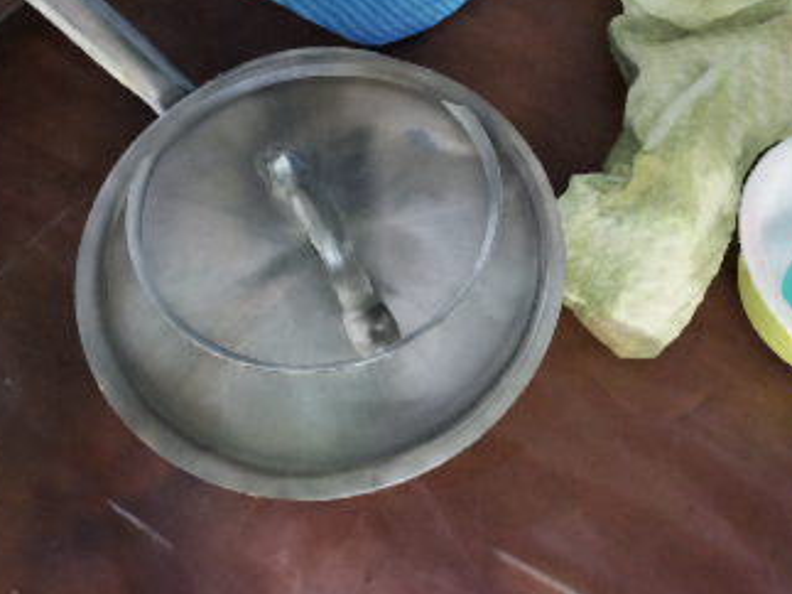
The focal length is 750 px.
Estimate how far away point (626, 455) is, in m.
0.350
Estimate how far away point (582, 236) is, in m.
0.359
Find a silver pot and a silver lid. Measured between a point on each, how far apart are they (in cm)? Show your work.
Silver pot: pixel (150, 82), depth ≈ 33.6 cm
Silver lid: pixel (310, 180), depth ≈ 26.4 cm
Gap across the image ≈ 10.0 cm
Depth gap = 33.6 − 26.4 = 7.2 cm
Straight-line distance = √(gap across the image² + depth gap²) = √(10.0² + 7.2²) = 12.3 cm
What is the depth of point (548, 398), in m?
0.360
